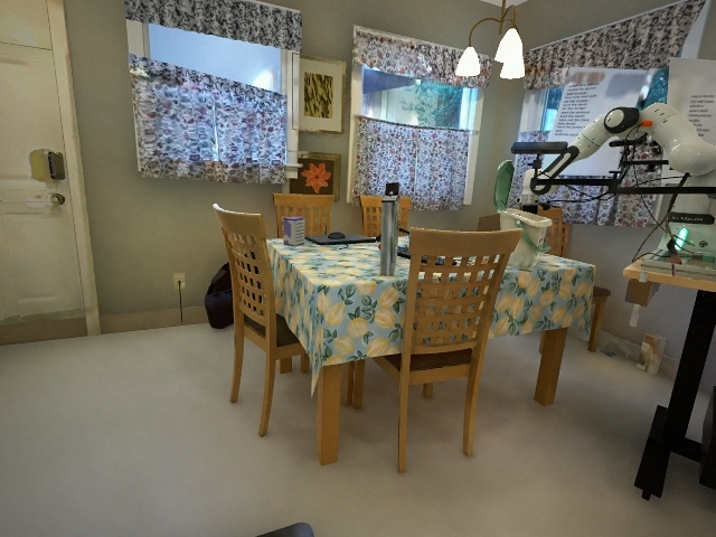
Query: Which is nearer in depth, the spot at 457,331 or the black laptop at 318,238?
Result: The spot at 457,331.
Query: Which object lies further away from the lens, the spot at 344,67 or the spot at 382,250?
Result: The spot at 344,67.
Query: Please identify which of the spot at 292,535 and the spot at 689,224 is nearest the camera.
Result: The spot at 292,535.
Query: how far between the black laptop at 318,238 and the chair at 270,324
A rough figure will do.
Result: Approximately 2 ft.
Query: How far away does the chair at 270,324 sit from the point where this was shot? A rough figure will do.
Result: Approximately 5 ft.
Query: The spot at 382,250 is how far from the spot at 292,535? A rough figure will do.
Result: Approximately 3 ft.
